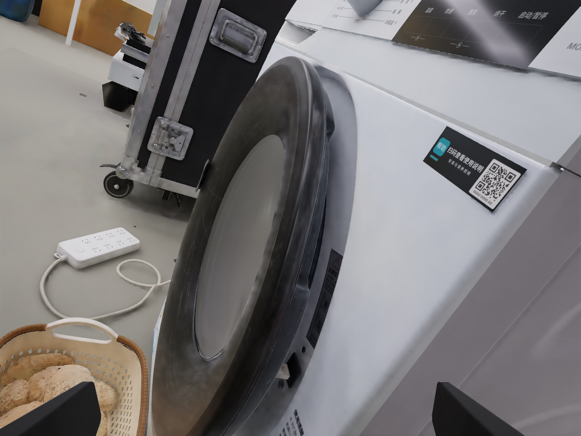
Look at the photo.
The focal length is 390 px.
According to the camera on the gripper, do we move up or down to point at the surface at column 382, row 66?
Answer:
Up.
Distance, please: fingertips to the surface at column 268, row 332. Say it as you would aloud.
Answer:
Seven inches.
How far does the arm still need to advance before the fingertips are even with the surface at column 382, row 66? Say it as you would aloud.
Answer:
Eleven inches.
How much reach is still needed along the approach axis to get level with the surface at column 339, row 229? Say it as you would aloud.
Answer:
Nine inches.
